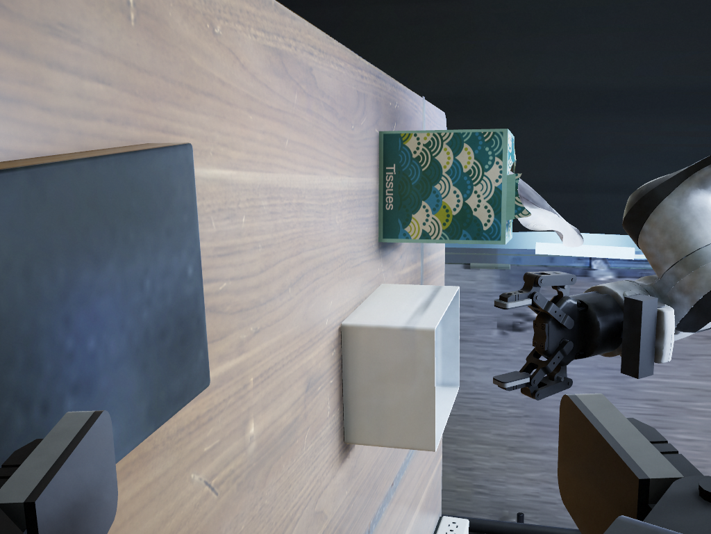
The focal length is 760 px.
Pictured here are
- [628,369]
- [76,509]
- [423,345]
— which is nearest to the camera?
[76,509]

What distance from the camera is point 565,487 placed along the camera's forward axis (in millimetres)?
144

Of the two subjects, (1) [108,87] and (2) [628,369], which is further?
(2) [628,369]

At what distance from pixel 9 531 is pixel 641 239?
3.004ft

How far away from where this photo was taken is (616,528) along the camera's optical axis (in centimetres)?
8.5

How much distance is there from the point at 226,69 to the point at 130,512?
9.10 inches

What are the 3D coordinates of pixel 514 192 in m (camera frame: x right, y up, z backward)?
(0.154, 0.072, -0.736)

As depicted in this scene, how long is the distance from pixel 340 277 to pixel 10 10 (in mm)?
417

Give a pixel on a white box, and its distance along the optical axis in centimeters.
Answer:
(396,327), 63.4 centimeters

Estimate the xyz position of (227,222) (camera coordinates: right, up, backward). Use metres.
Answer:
(-0.071, 0.024, -0.421)

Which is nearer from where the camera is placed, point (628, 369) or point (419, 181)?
point (419, 181)

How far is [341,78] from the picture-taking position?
0.633 meters

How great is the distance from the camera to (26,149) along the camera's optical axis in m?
0.261

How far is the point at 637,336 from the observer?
84.7cm

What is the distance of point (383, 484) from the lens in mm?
834

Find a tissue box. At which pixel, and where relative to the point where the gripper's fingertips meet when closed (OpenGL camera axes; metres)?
[459,182], offset (0.106, 0.116, -0.593)

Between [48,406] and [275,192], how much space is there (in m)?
0.268

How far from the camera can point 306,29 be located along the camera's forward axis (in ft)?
1.778

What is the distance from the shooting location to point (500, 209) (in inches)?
29.17
